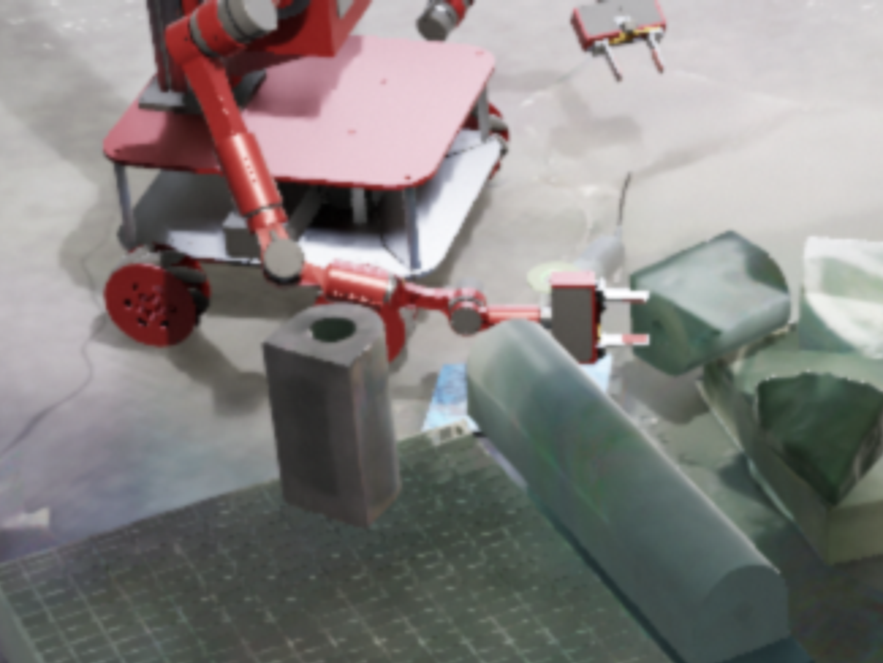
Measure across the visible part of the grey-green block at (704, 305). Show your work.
Actual span ≈ 19.8 cm
Edge pixels: (680, 250), (726, 353)
Span in pixels = √((726 - 680)² + (353 - 250)²) = 113 px
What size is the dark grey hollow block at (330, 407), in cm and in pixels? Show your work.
Actual span ≈ 33.5 cm
Edge pixels: (319, 304), (343, 521)
Span in pixels = √((343 - 319)² + (521 - 304)²) = 218 px
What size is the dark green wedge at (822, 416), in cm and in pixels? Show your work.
Actual span ≈ 17.6 cm
Edge pixels: (782, 461), (855, 380)
Span in pixels = √((855 - 782)² + (461 - 380)²) = 109 px
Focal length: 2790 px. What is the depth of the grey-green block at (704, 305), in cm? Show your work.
Depth = focal length × actual span / span in pixels = 2790 × 19.8 / 113 = 488.9 cm
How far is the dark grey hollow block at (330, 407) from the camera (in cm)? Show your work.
Depth = focal length × actual span / span in pixels = 2790 × 33.5 / 218 = 428.7 cm
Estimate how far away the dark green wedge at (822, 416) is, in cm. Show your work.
Depth = focal length × actual span / span in pixels = 2790 × 17.6 / 109 = 450.5 cm
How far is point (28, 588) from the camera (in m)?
4.171
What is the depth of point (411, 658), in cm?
407.5
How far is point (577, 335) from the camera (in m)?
4.625
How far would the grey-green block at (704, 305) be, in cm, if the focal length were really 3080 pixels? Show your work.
Depth = focal length × actual span / span in pixels = 3080 × 19.8 / 113 = 539.7 cm
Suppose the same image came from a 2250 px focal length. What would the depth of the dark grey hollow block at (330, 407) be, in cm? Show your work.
Depth = focal length × actual span / span in pixels = 2250 × 33.5 / 218 = 345.8 cm
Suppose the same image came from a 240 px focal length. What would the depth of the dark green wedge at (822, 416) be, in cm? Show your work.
Depth = focal length × actual span / span in pixels = 240 × 17.6 / 109 = 38.8 cm
